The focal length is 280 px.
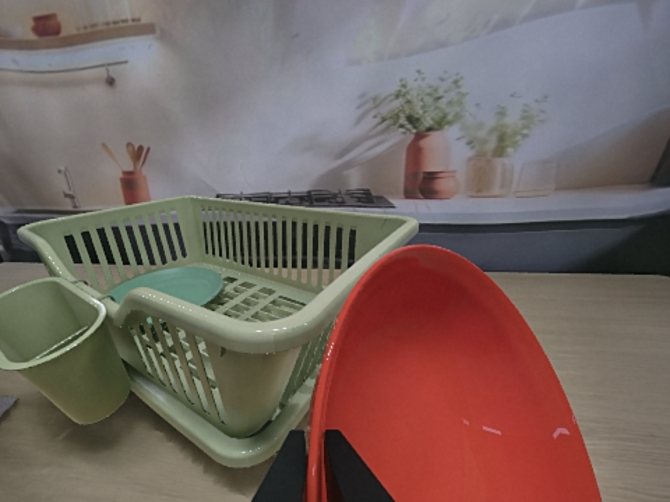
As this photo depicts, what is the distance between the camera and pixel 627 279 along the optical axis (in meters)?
0.65

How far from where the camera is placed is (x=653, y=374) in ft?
1.33

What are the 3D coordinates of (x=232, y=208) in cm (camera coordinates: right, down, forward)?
(-19.5, -7.8, 47.9)

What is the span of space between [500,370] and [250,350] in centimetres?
12.6

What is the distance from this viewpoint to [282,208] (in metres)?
0.43

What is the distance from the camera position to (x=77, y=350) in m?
0.18

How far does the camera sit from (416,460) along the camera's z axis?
0.13 metres

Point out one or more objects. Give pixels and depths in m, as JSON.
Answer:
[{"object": "light green dish rack", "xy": [263, 342], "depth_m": 0.134}, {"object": "light green cutlery holder", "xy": [52, 339], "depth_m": 0.253}]

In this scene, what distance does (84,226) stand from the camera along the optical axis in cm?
37.1

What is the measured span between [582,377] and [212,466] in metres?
0.44

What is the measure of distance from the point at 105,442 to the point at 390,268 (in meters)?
0.35

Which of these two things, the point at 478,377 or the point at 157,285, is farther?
the point at 157,285

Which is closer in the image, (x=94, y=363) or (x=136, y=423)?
(x=94, y=363)

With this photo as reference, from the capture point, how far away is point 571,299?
0.57m

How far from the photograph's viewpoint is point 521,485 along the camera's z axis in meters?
0.14

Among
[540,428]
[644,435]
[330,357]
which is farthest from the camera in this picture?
[644,435]

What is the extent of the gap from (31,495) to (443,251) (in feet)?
1.28

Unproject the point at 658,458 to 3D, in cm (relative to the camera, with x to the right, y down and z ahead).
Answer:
(28.3, 18.8, 30.3)
